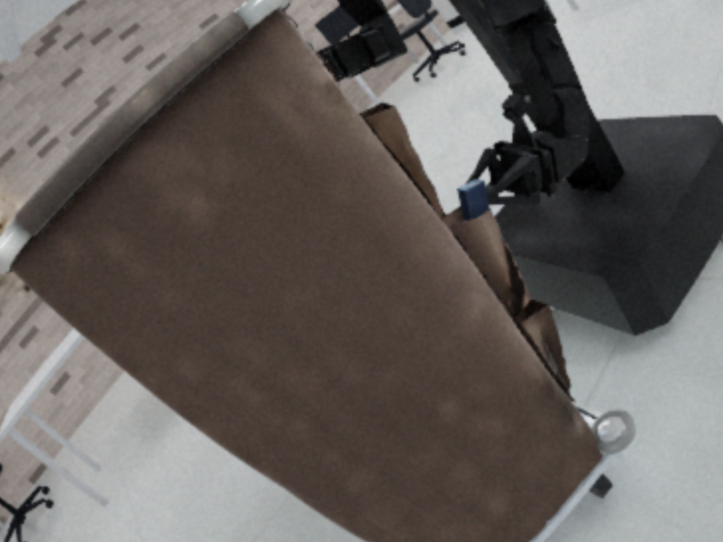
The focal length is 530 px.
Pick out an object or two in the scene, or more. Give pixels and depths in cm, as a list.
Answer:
- housekeeping cart (217, 205): 49.8 cm

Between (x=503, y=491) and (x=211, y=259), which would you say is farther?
(x=503, y=491)

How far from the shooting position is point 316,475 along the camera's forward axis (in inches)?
23.58

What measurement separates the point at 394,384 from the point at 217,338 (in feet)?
0.72

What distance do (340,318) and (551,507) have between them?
1.750 ft

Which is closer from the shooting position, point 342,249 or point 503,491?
point 342,249

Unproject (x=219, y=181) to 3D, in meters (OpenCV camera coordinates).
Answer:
(-0.138, -0.086, 0.495)

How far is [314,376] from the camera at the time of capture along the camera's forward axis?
574 millimetres

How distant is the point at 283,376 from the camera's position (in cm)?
56.0

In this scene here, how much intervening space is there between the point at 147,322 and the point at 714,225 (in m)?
1.25

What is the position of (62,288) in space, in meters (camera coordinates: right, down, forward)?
(-0.290, 0.018, 0.456)

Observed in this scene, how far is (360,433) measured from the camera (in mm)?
611

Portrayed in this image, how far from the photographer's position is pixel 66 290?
0.46 m

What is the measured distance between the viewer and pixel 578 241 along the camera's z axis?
119.5 centimetres

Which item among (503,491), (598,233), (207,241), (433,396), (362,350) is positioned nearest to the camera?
(207,241)

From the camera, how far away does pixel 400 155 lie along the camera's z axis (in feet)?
2.00

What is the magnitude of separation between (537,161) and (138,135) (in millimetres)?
484

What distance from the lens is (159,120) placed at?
1.523 ft
